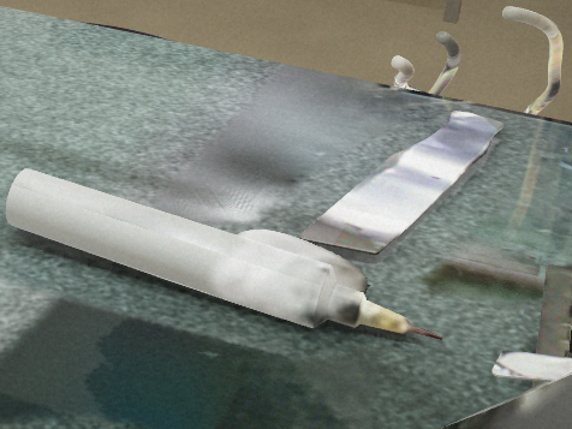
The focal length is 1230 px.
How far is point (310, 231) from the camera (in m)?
0.335
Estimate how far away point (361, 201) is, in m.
0.352
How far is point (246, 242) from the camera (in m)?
0.307
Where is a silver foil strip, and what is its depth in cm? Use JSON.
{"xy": [468, 141], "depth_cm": 39.4}
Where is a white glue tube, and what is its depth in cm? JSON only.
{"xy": [260, 280], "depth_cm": 29.9}
